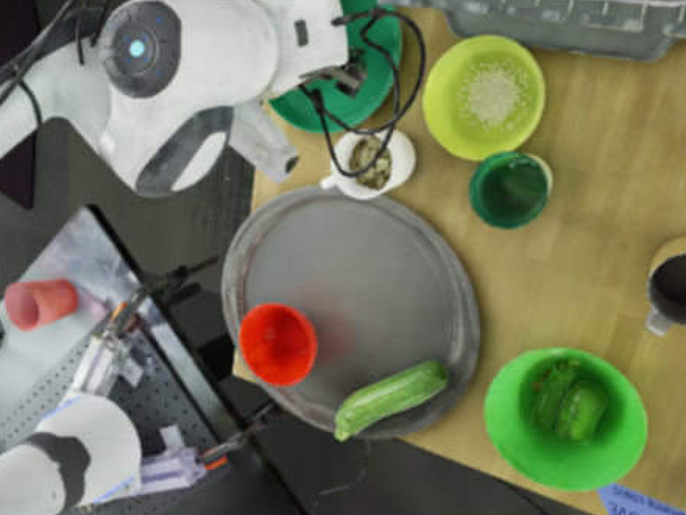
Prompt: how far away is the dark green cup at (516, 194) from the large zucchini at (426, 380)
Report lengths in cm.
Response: Roughly 23.3 cm in a straight line.

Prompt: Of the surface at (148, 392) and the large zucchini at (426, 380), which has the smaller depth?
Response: The large zucchini at (426, 380), I think.

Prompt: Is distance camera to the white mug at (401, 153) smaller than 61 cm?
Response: no

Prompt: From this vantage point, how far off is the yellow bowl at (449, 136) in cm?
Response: Estimated at 79.5 cm.

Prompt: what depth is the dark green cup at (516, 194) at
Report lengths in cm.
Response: About 80.2 cm from the camera.

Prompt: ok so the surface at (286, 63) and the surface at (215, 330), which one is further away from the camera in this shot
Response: It would be the surface at (215, 330).

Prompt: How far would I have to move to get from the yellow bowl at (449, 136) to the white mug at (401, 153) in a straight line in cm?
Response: Roughly 5.4 cm in a straight line.

